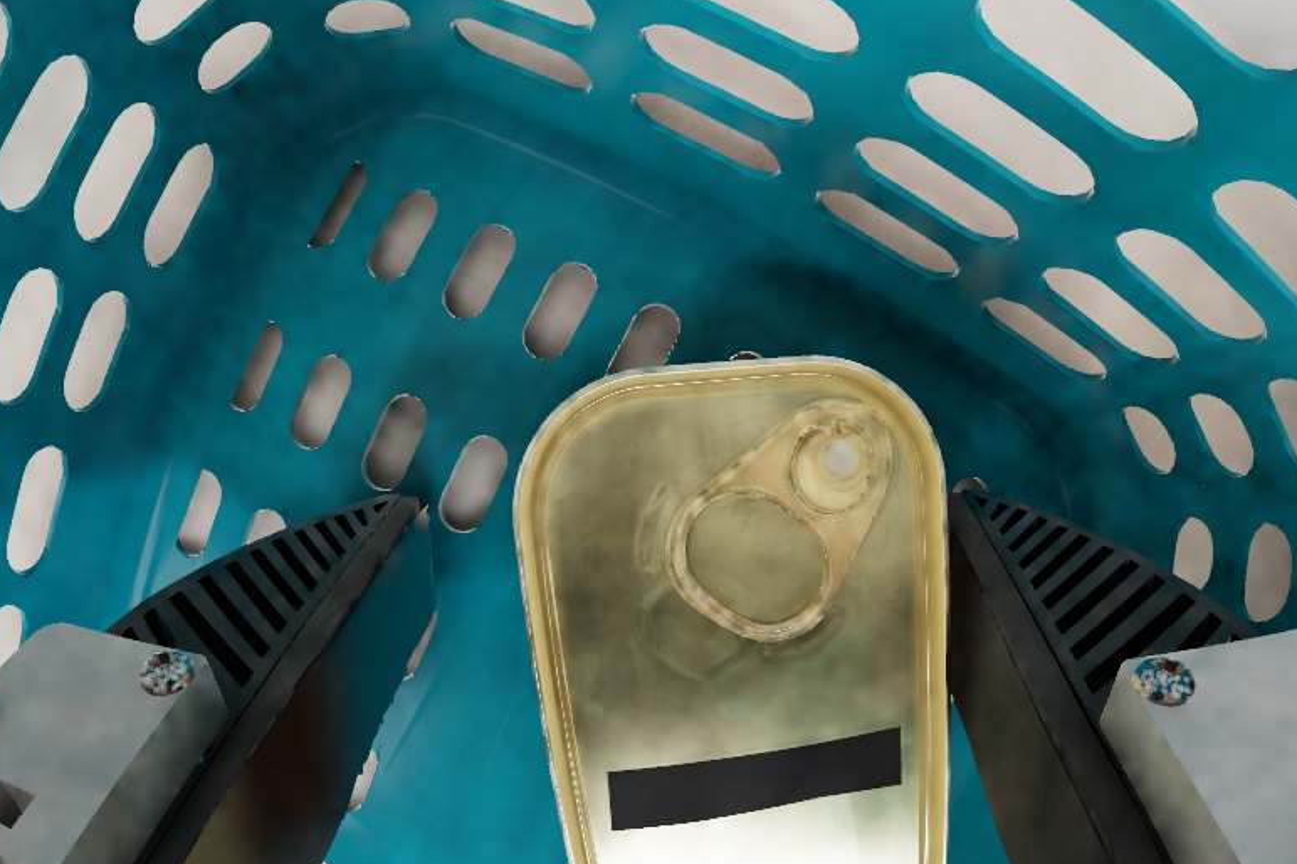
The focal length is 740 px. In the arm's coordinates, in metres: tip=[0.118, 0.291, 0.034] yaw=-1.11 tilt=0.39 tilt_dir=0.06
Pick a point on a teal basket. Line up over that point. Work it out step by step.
Teal basket: at (504, 148)
Spot straight below the gripper: (672, 539)
Error right in the image: about -0.034 m
Error up in the image: about 0.075 m
Image right, in the arm's axes = (cos(yaw), sin(yaw)) = (cos(-1.11), sin(-1.11)) = (0.445, -0.896)
Image up, in the arm's axes = (-sin(yaw), cos(yaw)) = (0.896, 0.445)
Move = error right * image right + error up * image up = -0.034 * (0.445, -0.896) + 0.075 * (0.896, 0.445) = (0.052, 0.064) m
Goal = tip + move = (0.118, 0.291) + (0.052, 0.064) = (0.170, 0.355) m
Length of the move = sqrt(0.052^2 + 0.064^2) = 0.082 m
Already lined up (within 0.02 m)? 0.082 >= 0.02, so no
